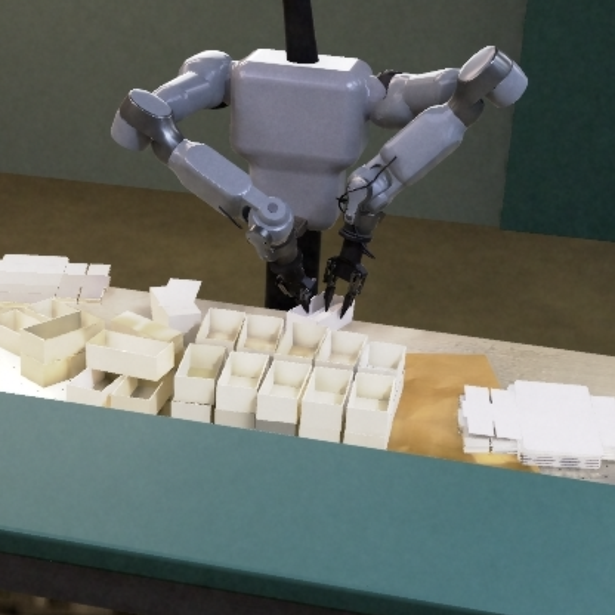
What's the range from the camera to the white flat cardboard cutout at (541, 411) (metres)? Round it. Roughly 2.9m
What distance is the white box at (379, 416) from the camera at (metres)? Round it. Roughly 2.7m
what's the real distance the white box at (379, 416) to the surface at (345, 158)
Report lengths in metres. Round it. Roughly 0.8m
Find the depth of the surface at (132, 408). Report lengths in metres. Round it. Roughly 2.8m
